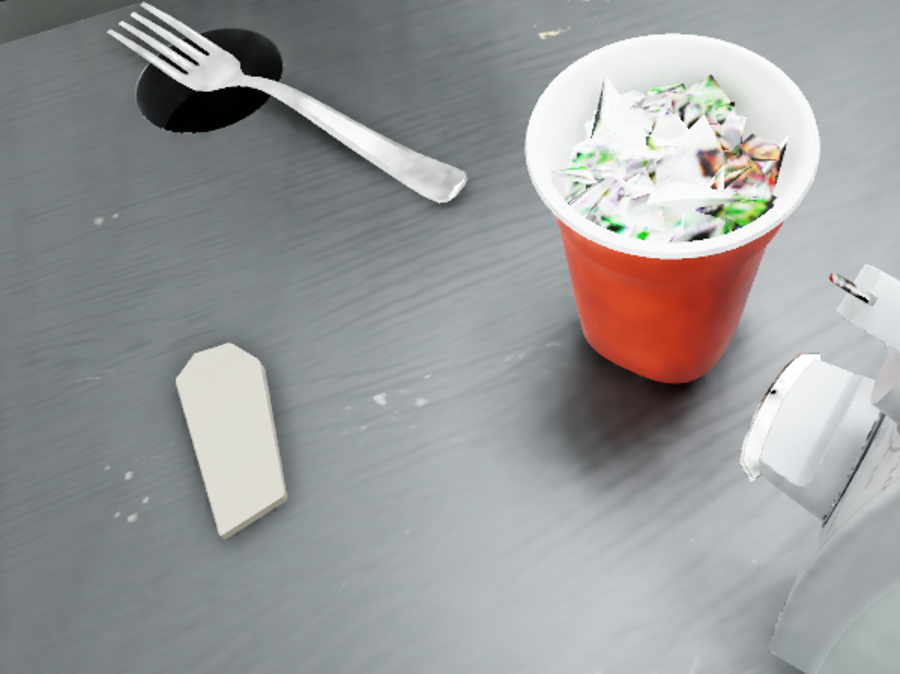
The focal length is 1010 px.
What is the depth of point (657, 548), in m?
0.303
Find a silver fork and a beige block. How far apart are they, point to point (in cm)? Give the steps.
Silver fork: at (448, 183), depth: about 38.7 cm
Beige block: at (242, 452), depth: about 32.5 cm
Offset across the image: about 10.8 cm
Depth offset = 38.7 - 32.5 = 6.2 cm
Total distance = sqrt(offset across the image^2 + depth offset^2) = sqrt(10.8^2 + 6.2^2) = 12.5 cm
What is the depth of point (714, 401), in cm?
33.1
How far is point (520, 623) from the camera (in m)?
0.293
